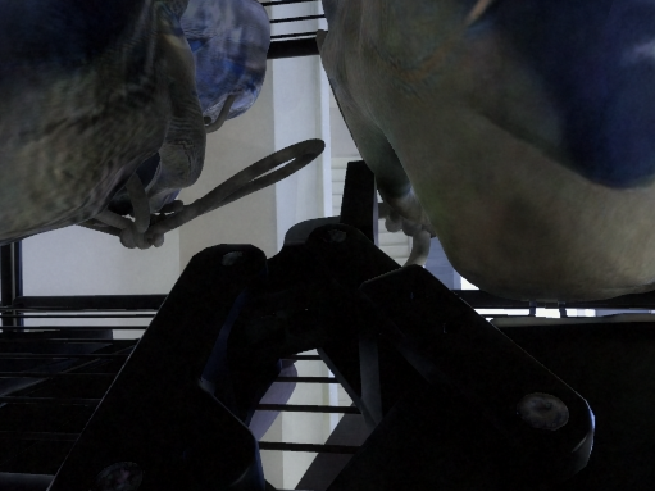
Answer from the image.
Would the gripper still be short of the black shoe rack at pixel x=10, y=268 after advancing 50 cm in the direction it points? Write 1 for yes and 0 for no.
0
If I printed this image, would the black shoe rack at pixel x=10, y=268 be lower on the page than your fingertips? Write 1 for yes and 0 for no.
1
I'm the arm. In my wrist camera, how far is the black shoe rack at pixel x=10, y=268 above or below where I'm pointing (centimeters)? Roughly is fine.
19 down
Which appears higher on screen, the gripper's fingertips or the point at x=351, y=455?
the gripper's fingertips
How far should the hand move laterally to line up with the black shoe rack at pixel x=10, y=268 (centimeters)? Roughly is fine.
31 to the left
